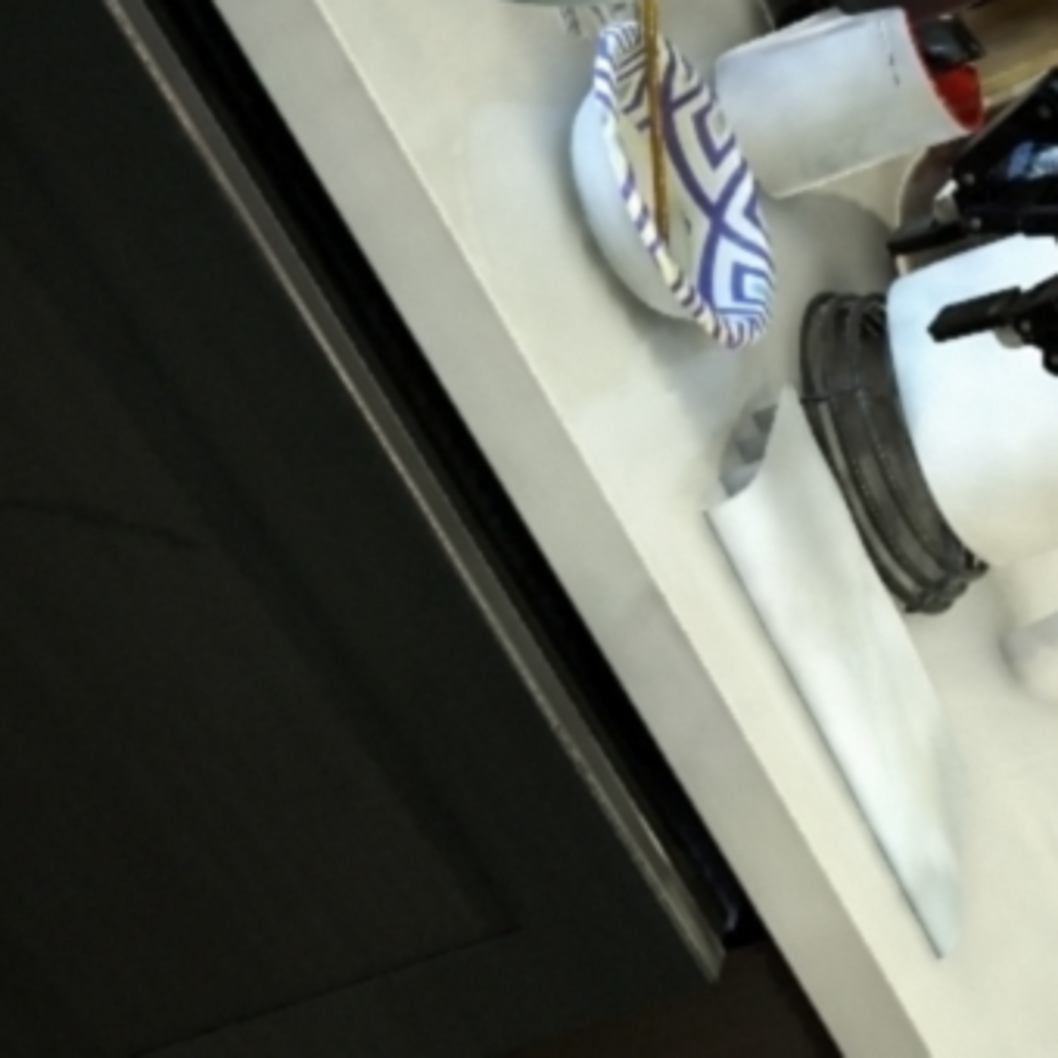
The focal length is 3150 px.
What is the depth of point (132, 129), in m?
1.176
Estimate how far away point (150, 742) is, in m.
1.308
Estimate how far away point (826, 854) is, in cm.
135.0
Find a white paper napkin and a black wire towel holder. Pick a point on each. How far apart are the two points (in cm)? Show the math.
White paper napkin: pixel (866, 711), depth: about 140.4 cm
Black wire towel holder: pixel (866, 303), depth: about 156.0 cm
Difference in the image plane: about 18.2 cm
Depth difference = 156.0 - 140.4 = 15.6 cm
Total distance = sqrt(difference in the image plane^2 + depth difference^2) = sqrt(18.2^2 + 15.6^2) = 24.0 cm
